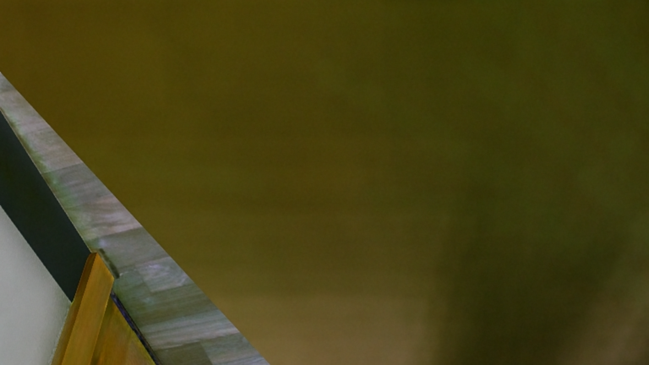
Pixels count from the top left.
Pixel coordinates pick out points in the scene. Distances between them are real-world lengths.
**The point at x=126, y=358 and the point at x=106, y=324: distance? Roughly is fine.**
Taking depth into account, the point at x=126, y=358 and the point at x=106, y=324 are 8 centimeters apart.

**The point at x=136, y=344 and the point at x=132, y=333: distance? Roughly is fine.**
Taking depth into account, the point at x=136, y=344 and the point at x=132, y=333 are 2 centimeters apart.

**The point at x=108, y=310 and the point at x=117, y=318: distance? Roughly is fine.**
Taking depth into account, the point at x=108, y=310 and the point at x=117, y=318 are 3 centimeters apart.

**Report the depth value at the point at x=106, y=324. Roughly is fine.**
The depth of the point at x=106, y=324 is 115 centimeters.

**What's the distance from my viewpoint to the point at x=107, y=314? Roughly is fine.**
The scene depth at the point at x=107, y=314 is 116 centimeters.

**Taking 57 centimeters as the threshold, is the point at x=117, y=318 beyond it from the camera? Answer yes or no.**
Yes.

**For this image, determine the depth of the point at x=132, y=333. Roughly is fine.**
From the viewpoint of this photo, the point at x=132, y=333 is 123 centimeters away.

